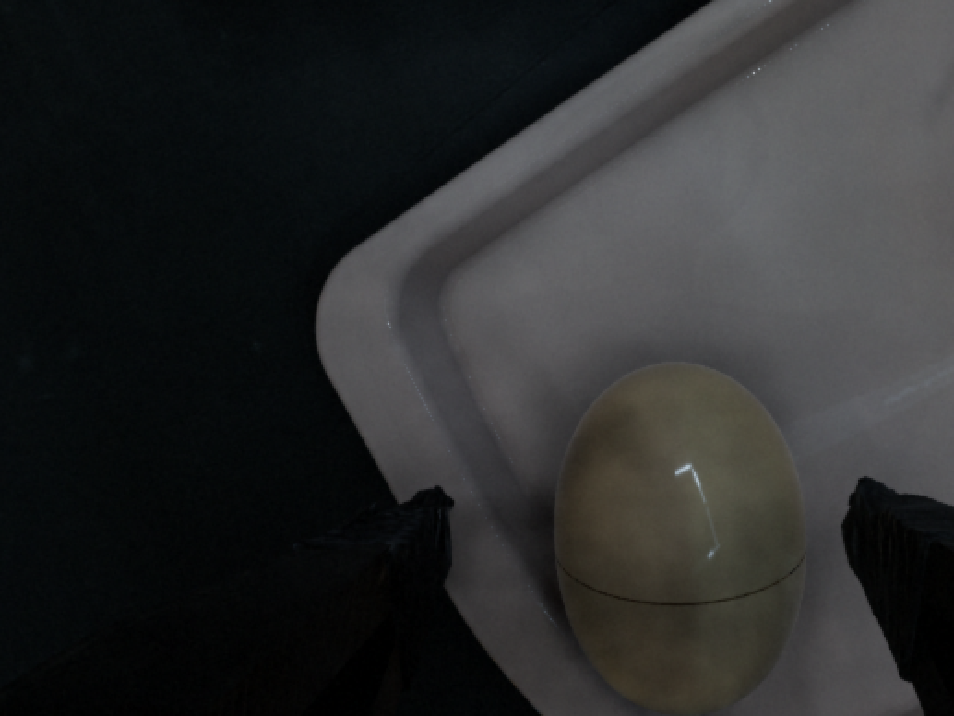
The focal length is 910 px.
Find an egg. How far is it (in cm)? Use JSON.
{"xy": [685, 486], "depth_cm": 13.4}
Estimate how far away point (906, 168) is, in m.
0.161
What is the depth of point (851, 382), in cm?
17.0
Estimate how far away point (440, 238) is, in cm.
15.7
